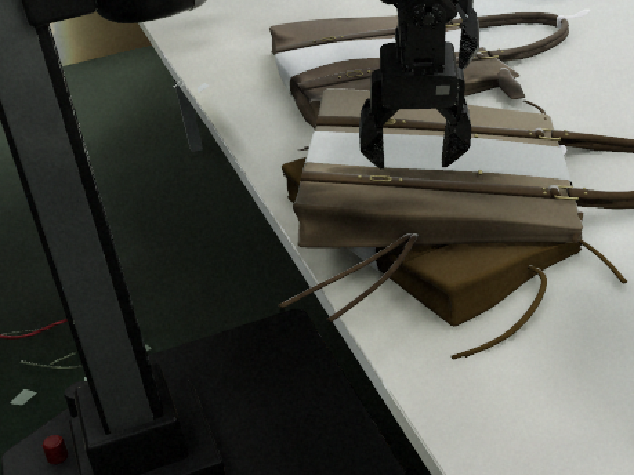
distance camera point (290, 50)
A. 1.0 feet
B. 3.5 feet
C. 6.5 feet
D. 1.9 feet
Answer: C
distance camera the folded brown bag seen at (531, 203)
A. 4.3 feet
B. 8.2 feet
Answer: A
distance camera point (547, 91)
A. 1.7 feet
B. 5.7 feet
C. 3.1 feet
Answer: B
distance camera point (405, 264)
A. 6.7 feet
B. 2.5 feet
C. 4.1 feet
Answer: C
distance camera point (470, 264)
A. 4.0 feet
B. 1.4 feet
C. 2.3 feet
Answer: A
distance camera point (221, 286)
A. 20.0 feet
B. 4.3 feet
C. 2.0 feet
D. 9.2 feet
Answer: D
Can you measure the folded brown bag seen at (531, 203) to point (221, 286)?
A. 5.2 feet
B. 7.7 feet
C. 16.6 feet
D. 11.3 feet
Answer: A
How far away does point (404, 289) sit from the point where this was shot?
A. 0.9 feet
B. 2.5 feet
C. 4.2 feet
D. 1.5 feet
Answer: C
